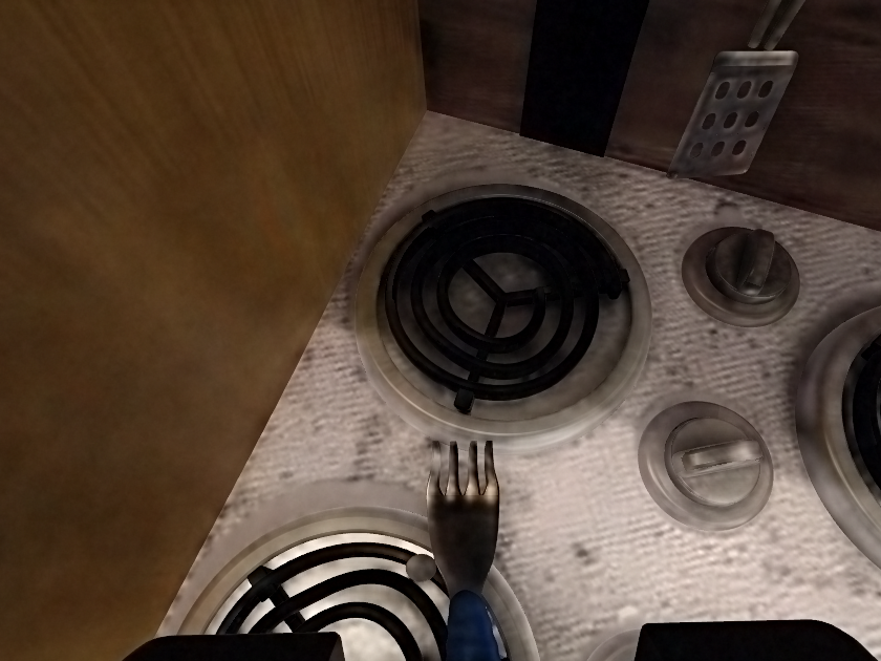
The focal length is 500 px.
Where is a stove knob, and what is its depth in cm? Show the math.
Position in the image: (721, 474)
Edges: (701, 504), (722, 419)
Apparent size = √((722 − 701)² + (504 − 419)²) = 88 px
Physical size ≈ 3.6 cm
Distance from the camera = focal length × physical size ÷ apparent size = 500 × 3.6 ÷ 88 = 20.5 cm
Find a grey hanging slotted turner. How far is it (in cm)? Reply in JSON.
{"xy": [688, 167], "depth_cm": 19.0}
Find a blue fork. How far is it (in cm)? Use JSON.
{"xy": [449, 521], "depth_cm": 17.2}
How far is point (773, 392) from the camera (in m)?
0.22
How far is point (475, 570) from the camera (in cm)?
16.4
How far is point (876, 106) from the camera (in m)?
0.20
